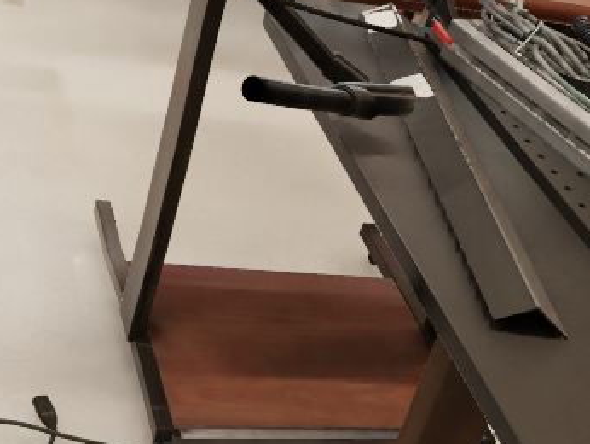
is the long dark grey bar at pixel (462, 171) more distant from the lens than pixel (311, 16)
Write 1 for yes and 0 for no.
0
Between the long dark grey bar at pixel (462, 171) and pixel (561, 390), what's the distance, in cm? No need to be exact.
roughly 24 cm
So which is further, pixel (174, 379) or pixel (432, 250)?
pixel (174, 379)
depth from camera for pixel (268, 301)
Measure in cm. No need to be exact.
roughly 200 cm
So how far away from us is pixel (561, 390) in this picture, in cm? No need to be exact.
roughly 77 cm
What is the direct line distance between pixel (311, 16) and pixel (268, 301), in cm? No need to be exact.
roughly 86 cm
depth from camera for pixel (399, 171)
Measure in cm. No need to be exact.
roughly 97 cm
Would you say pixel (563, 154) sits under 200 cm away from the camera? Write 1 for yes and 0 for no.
1
